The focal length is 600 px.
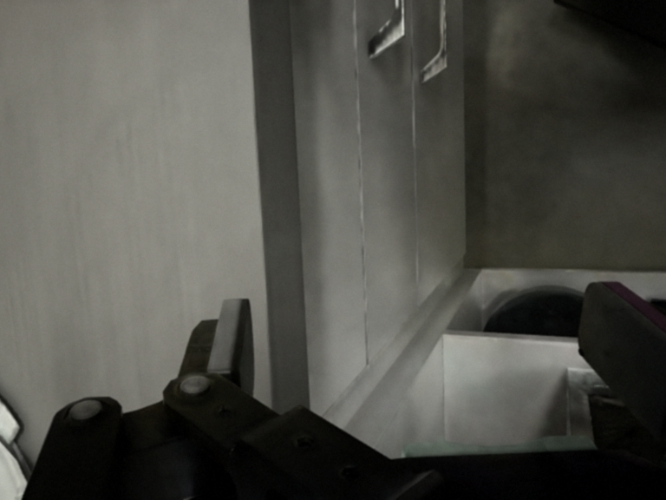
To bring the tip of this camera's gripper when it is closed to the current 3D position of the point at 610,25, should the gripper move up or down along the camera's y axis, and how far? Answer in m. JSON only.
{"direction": "up", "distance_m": 0.357}

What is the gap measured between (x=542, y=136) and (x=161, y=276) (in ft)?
3.08

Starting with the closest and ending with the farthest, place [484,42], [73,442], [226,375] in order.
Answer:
[73,442] → [226,375] → [484,42]

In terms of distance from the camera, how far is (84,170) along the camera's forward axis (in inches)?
10.05

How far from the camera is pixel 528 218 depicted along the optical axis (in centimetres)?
108.3

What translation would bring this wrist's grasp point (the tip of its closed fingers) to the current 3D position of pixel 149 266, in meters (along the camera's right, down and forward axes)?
(-0.098, -0.007, 0.081)

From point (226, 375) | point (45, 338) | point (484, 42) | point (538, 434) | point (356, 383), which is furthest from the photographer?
point (484, 42)

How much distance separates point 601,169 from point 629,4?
10.10 inches

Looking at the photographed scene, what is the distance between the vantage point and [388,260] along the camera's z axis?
0.54 metres

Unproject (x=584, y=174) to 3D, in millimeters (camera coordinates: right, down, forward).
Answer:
(425, -127, 1043)

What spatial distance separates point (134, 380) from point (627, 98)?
982mm

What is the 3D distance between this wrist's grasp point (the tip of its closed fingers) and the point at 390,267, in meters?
0.38

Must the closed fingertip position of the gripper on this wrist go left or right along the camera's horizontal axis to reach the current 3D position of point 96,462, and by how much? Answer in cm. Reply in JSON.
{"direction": "left", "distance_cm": 5.7}

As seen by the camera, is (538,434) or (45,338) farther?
(538,434)

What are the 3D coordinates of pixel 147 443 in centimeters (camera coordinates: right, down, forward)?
(-3.2, 3.3, 10.2)

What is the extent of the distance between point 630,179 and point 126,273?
969mm

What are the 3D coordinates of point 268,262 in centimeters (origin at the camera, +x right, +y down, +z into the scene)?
(-2.6, 0.5, 23.6)

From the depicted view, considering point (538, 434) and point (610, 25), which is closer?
point (538, 434)

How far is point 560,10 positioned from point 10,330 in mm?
1006

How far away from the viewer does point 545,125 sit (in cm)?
105.2

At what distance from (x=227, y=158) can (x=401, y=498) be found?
178 millimetres

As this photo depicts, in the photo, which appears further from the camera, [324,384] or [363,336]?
[363,336]

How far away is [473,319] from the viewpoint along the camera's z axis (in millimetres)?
907

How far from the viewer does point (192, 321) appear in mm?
248

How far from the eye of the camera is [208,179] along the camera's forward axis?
235 millimetres

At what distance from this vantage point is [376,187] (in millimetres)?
500

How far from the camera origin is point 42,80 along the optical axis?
25.6cm
